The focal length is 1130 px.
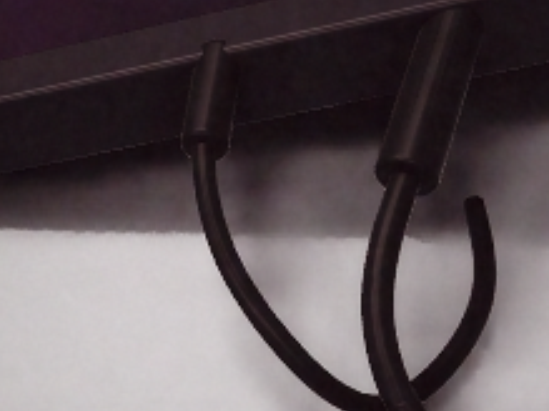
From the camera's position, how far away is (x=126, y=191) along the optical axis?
0.614ft

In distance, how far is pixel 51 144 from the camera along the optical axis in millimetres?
175

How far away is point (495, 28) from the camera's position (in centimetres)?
16.6

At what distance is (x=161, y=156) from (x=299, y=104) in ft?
0.105

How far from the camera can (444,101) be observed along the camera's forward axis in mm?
155

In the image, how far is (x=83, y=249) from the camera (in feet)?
0.583

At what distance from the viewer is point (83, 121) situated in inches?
6.80

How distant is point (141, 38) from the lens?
0.566 ft

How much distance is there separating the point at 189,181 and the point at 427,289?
1.73 inches

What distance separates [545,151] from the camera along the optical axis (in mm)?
197

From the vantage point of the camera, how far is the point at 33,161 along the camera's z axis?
0.177m

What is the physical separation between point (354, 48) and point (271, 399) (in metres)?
0.052

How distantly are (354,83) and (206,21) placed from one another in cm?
2.4

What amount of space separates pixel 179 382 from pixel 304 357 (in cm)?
2.1

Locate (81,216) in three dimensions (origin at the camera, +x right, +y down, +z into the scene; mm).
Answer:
(-32, 2, 183)

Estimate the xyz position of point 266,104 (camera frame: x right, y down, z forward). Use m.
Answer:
(-0.001, -0.015, 0.172)

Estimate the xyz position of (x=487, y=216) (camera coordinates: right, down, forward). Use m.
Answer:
(0.033, 0.002, 0.179)
